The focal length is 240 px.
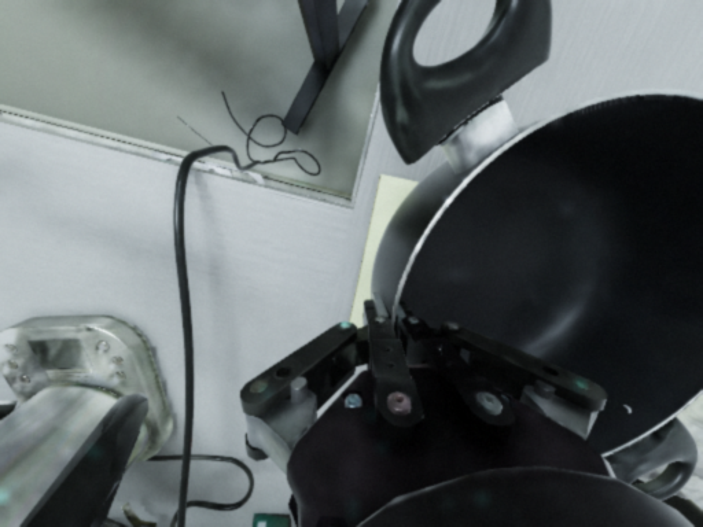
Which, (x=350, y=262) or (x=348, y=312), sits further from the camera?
(x=348, y=312)

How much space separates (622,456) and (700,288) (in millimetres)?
140

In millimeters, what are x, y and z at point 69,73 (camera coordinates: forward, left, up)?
(971, 1139, 768)

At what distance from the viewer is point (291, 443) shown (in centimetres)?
6.8

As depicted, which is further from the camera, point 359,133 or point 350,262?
point 359,133

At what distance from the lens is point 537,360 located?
9.6 cm

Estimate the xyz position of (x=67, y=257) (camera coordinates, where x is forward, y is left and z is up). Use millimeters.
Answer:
(275, 325, 7)

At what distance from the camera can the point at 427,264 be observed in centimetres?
23.3

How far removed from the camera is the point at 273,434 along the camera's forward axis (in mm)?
70

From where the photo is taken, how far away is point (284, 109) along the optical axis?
3.374 ft

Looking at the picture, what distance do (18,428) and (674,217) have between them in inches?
24.05

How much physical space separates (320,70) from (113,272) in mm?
1008

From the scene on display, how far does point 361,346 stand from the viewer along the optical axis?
11.4 cm

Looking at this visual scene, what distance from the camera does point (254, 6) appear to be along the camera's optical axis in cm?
92.2

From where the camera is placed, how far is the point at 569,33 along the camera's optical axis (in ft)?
0.732

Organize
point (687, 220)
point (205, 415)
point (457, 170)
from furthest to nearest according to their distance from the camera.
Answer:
point (205, 415)
point (687, 220)
point (457, 170)

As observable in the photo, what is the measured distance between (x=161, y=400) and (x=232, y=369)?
0.106 m
